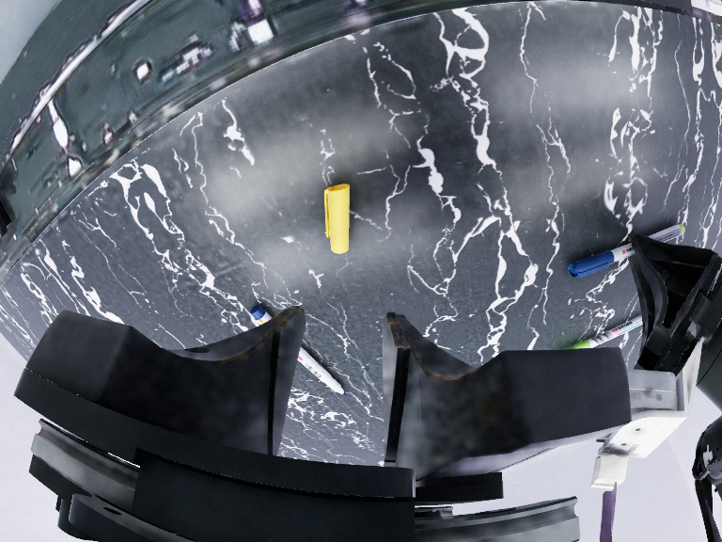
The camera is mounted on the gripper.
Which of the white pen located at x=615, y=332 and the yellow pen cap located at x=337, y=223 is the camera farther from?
the white pen

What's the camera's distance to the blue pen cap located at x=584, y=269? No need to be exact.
20 centimetres

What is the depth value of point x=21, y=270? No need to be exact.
20 centimetres

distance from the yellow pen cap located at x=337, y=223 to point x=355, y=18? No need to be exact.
11 centimetres

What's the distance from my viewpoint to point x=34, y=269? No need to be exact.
20 centimetres

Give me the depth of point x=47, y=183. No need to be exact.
15 centimetres

